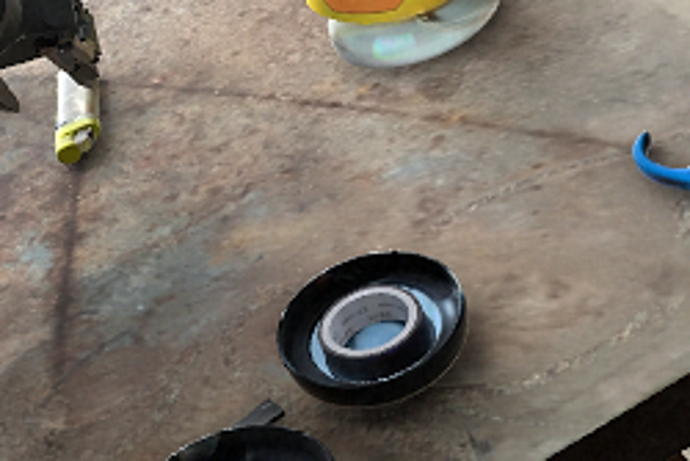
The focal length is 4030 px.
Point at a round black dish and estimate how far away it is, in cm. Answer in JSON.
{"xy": [293, 351], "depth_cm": 201.8}
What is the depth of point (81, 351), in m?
2.10
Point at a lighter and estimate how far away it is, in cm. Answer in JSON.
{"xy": [70, 95], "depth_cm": 228.1}
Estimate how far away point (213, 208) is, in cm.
216.1
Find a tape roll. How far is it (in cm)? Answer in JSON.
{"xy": [362, 310], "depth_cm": 202.6}
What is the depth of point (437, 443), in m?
1.95
